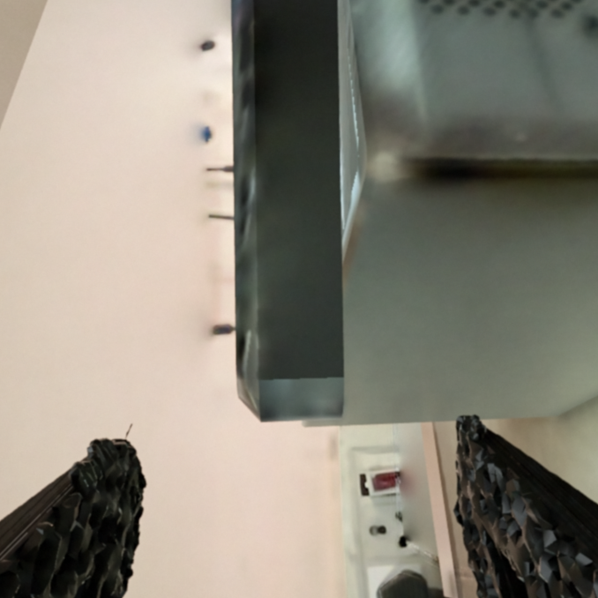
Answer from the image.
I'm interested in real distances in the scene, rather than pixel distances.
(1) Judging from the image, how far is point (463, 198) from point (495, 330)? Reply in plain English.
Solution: About 8.9 centimetres, straight-line.
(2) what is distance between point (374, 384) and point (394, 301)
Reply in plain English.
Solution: My estimate is 9.7 centimetres.
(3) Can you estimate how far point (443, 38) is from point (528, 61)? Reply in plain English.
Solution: Best guess: 2.0 centimetres.
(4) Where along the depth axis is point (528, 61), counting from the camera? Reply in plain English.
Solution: Its depth is about 11.5 centimetres.
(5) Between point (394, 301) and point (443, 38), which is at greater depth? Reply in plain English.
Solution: Point (394, 301) is the farther one.
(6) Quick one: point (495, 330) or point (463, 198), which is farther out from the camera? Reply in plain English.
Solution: It would be point (495, 330).
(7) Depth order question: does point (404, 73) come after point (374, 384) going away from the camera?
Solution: Nope
